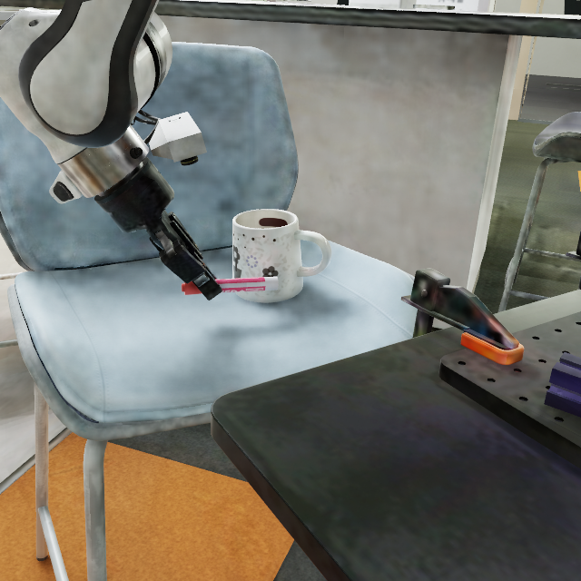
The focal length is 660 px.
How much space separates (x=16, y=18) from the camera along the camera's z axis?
2.026 ft

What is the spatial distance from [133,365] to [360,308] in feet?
0.986

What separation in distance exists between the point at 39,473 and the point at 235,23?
4.223 ft

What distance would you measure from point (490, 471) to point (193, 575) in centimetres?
99.2

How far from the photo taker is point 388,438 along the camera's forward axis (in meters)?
0.377

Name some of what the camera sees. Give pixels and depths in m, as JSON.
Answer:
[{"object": "white mug", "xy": [258, 247], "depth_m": 0.842}, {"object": "chair", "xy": [557, 141], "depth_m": 1.869}, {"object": "marker", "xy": [247, 282], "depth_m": 0.807}]

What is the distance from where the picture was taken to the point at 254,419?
38.8 cm

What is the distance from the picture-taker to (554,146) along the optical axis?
1.883 meters

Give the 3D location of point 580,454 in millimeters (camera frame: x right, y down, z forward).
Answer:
(158, 89, 356)

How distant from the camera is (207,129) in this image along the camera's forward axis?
103.6 cm

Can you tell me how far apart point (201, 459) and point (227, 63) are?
886mm

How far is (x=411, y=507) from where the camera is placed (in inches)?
12.86

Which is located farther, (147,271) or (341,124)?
(341,124)

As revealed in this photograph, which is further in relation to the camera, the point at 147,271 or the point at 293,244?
the point at 147,271

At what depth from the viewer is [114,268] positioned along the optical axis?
96.1cm

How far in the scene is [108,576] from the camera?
119.3 centimetres

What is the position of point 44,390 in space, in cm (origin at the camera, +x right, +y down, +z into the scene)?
(-23.8, 9.7, 63.3)

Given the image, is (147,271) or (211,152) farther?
(211,152)
